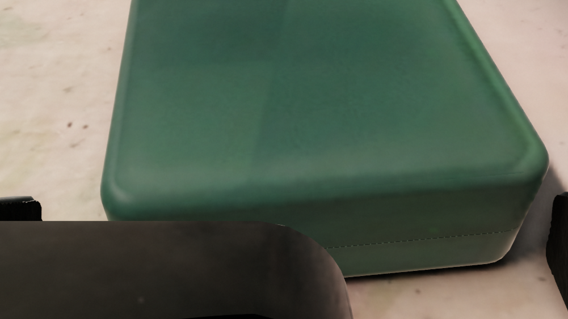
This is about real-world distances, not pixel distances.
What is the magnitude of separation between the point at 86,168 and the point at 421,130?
7.4 centimetres

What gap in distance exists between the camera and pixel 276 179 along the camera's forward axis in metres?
0.086

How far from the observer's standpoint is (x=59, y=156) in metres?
0.128

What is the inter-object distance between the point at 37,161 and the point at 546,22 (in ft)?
0.462

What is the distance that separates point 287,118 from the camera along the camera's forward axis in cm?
9.5

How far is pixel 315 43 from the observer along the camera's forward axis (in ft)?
0.363

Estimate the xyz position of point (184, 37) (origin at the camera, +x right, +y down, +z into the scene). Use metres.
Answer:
(-0.020, -0.024, 0.113)

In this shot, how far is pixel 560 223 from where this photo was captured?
99 mm

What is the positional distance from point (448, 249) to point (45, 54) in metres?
0.118

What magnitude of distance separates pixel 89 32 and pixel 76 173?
56 mm

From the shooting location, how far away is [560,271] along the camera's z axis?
3.89 inches

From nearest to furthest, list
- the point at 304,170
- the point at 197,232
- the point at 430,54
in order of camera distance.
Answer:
the point at 197,232 → the point at 304,170 → the point at 430,54

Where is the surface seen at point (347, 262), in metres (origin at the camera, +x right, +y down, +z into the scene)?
(0.011, 0.018, 0.098)

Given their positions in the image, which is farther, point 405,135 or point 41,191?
point 41,191

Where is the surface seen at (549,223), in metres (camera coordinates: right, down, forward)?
(0.053, 0.013, 0.113)

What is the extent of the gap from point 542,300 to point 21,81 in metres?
0.131

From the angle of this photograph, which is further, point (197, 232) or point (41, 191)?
point (41, 191)

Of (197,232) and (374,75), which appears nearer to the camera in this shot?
(197,232)

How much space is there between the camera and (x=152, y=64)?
106 millimetres

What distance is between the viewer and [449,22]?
11.5 centimetres

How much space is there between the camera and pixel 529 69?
0.148 meters

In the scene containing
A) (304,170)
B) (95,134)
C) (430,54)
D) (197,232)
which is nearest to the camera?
(197,232)
